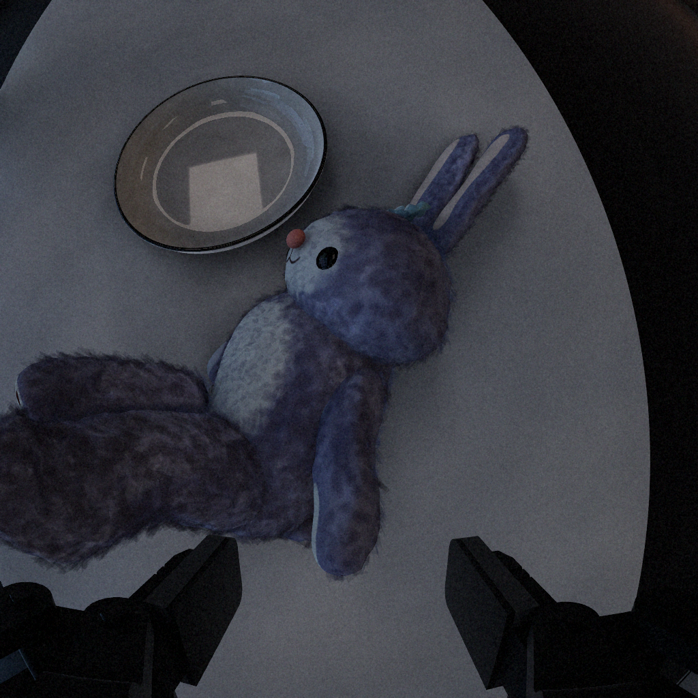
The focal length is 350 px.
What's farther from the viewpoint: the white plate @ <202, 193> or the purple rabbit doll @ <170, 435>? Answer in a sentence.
Comparing the purple rabbit doll @ <170, 435> and the white plate @ <202, 193>, the more distant object is the white plate.
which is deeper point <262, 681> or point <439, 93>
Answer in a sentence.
Comparing point <439, 93> and point <262, 681>, the more distant object is point <439, 93>.
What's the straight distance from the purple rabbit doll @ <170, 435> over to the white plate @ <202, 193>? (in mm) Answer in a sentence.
The actual distance between the purple rabbit doll @ <170, 435> and the white plate @ <202, 193> is close to 214 mm.
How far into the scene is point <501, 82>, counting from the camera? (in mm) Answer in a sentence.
The distance from the camera to point <501, 82> is 312 mm.
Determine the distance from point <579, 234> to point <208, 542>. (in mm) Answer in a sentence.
The straight-line distance between point <579, 234> and point <208, 542> is 401 mm.
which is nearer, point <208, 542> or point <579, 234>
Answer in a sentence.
Comparing point <208, 542> with point <579, 234>, the nearer to the camera is point <208, 542>.
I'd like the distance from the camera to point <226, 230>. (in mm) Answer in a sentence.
From where the picture was taken, point <226, 230> is about 254 mm away.
